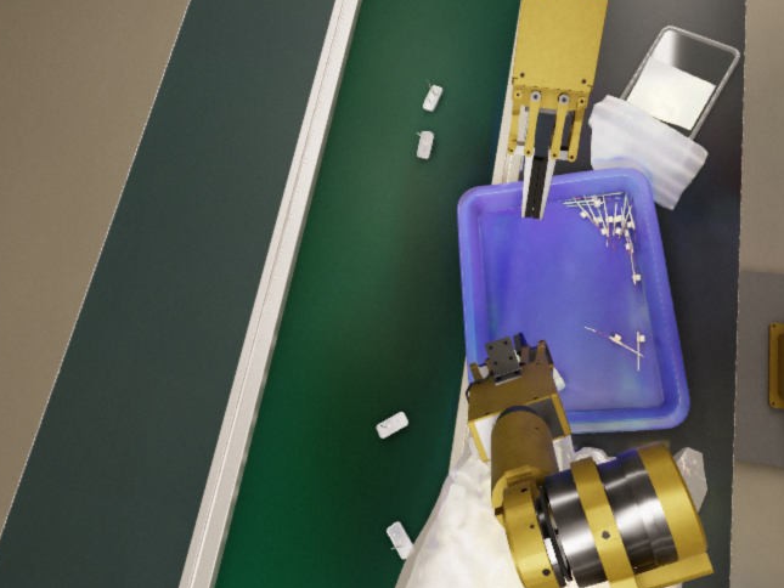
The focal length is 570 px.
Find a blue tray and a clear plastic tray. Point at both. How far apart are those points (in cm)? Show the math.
Blue tray: pixel (605, 385), depth ≈ 73.0 cm
Clear plastic tray: pixel (671, 44), depth ≈ 86.4 cm
Offset across the image ≈ 50.1 cm
Depth offset = 86.4 − 73.0 = 13.4 cm
Straight-line distance = √(offset across the image² + depth offset²) = √(50.1² + 13.4²) = 51.9 cm
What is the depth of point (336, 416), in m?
0.803
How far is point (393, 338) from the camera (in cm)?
82.2
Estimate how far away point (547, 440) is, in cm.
43.5
